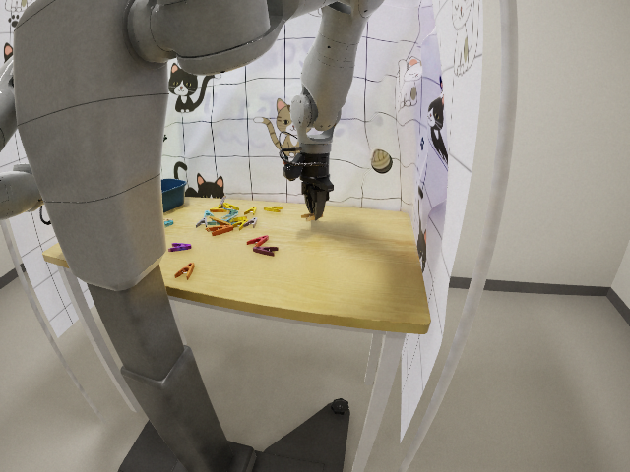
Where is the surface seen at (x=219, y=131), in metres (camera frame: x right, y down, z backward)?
(-0.297, -0.325, -0.895)

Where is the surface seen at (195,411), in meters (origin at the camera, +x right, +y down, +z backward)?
(-0.255, 0.375, -0.557)

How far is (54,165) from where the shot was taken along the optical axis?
0.907 ft

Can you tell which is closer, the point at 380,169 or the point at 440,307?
the point at 440,307

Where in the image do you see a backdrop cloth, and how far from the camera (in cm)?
(446,62), 40.3 cm

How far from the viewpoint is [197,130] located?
0.908 metres

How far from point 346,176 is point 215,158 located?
1.381ft

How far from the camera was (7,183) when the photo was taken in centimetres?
34.9

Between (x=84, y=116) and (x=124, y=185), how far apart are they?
10.2 cm

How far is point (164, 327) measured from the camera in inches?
18.90

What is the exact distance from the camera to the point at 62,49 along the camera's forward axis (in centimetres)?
20.8

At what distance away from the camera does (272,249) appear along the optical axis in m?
0.678

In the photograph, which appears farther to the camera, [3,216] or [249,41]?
[3,216]

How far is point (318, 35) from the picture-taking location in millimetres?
496

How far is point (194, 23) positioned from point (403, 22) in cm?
70.5

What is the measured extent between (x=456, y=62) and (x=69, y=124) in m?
0.480

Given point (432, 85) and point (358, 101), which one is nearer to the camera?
point (432, 85)

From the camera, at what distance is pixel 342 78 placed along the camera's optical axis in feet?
1.779
